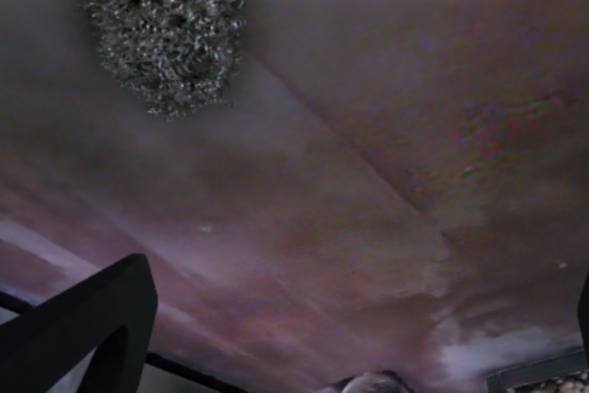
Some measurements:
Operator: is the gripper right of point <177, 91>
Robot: Yes
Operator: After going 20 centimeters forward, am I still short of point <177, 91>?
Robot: No
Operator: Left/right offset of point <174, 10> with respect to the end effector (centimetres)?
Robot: 6.3 to the left
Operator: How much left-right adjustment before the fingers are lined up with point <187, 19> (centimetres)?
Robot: 6.1 to the left
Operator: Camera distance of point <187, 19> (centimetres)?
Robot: 18.9
